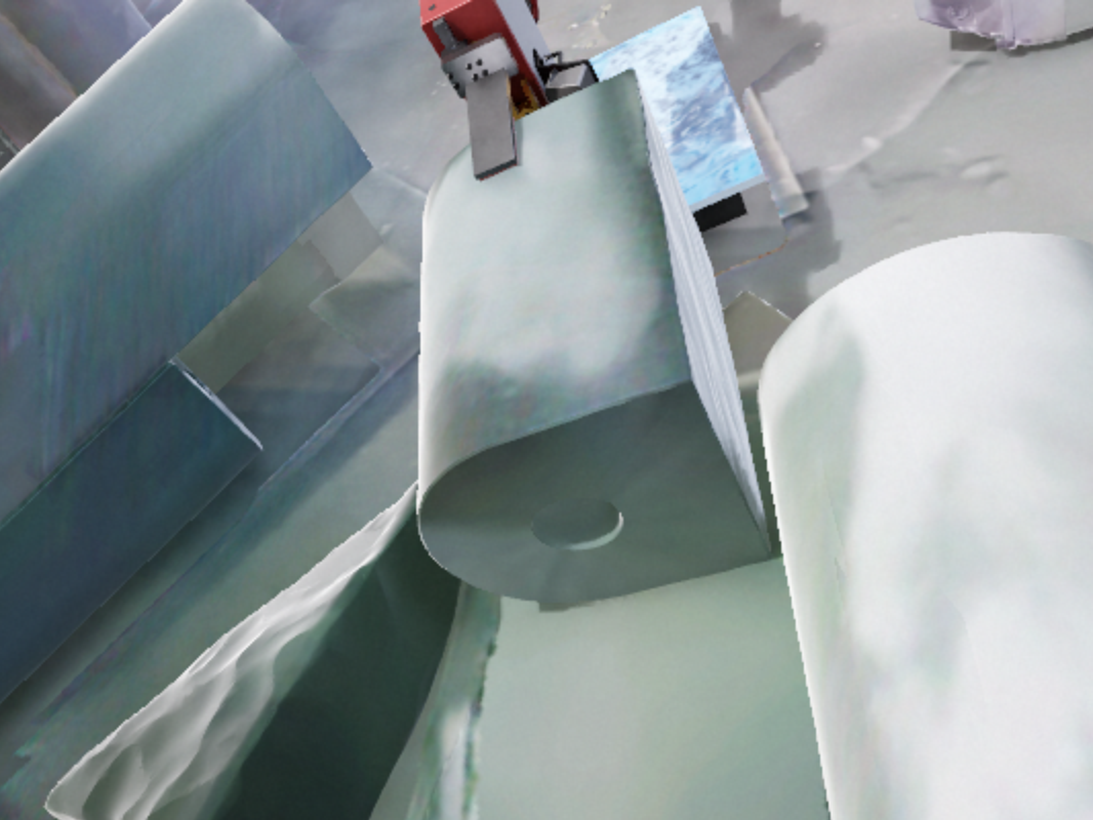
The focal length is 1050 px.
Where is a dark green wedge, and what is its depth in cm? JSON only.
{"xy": [296, 722], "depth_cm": 52.0}
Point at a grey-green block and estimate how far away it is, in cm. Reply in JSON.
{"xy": [585, 456], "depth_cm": 47.5}
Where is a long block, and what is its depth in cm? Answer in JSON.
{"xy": [68, 562], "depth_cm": 86.0}
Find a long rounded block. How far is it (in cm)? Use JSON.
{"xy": [78, 249], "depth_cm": 74.9}
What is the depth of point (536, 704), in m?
0.568
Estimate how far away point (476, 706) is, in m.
0.584
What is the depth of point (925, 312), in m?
0.392
